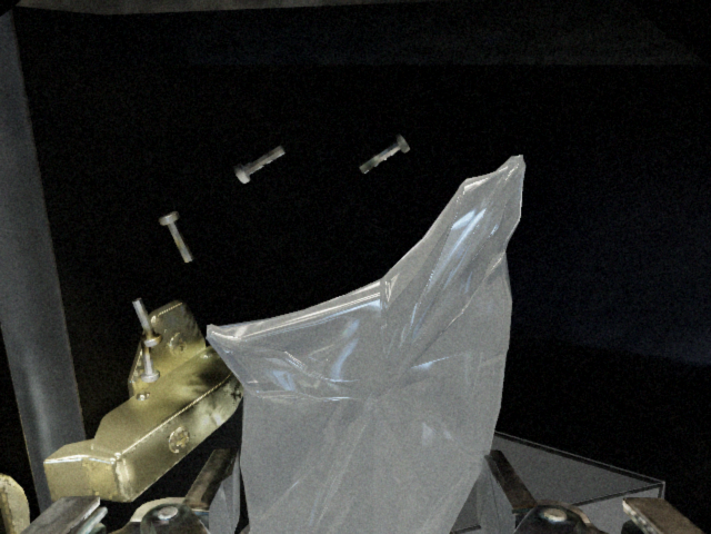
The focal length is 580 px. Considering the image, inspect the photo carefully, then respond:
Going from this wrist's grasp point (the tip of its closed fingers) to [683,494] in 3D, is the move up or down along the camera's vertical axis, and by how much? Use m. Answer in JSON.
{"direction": "down", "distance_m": 0.123}

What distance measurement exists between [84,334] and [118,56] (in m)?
0.073

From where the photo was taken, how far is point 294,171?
25.4 centimetres

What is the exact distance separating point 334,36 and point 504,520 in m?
0.122

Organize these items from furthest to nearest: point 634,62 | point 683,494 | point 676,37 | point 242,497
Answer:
point 683,494 → point 242,497 → point 634,62 → point 676,37

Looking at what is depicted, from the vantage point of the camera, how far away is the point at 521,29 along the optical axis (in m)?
0.110

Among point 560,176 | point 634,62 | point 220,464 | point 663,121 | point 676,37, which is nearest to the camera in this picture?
point 676,37

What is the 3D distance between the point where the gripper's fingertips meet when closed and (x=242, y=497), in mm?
87

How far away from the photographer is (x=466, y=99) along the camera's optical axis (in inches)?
22.15

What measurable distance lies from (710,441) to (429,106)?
40.9cm

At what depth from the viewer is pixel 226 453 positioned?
0.168m

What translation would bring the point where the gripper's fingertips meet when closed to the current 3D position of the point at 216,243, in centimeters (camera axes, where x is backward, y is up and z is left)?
(-2.3, 7.2, 5.1)

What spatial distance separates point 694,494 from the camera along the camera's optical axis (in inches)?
18.69

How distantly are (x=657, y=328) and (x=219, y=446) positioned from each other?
0.569 metres

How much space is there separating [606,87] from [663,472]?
1.214 feet

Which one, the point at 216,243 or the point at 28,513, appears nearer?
the point at 28,513

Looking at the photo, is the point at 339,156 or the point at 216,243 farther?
the point at 339,156

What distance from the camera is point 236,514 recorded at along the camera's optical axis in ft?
0.554

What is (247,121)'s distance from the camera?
8.43 inches

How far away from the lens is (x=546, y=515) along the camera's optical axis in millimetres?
128

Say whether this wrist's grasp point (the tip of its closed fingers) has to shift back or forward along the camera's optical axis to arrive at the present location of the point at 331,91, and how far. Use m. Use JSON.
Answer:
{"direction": "forward", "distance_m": 0.096}

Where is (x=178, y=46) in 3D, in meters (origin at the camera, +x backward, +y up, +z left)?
(-0.139, 0.053, 0.043)

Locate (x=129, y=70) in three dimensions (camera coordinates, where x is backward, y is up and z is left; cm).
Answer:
(-15.8, 5.3, 6.2)

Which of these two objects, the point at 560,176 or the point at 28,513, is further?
the point at 560,176

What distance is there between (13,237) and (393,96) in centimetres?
26.4

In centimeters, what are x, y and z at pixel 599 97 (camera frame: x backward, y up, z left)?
(-59.3, 17.4, -25.0)

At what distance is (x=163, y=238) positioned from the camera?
17.9cm
